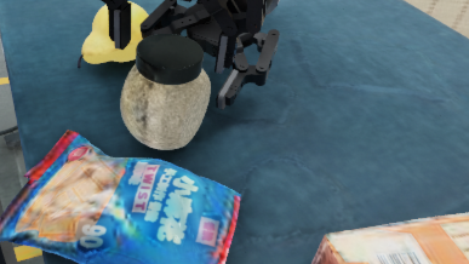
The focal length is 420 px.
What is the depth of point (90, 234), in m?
0.291
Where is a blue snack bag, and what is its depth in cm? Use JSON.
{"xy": [121, 236], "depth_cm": 29.1}
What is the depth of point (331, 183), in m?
0.406
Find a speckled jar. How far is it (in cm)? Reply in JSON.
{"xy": [171, 114], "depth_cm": 36.9}
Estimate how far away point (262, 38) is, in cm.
44.2
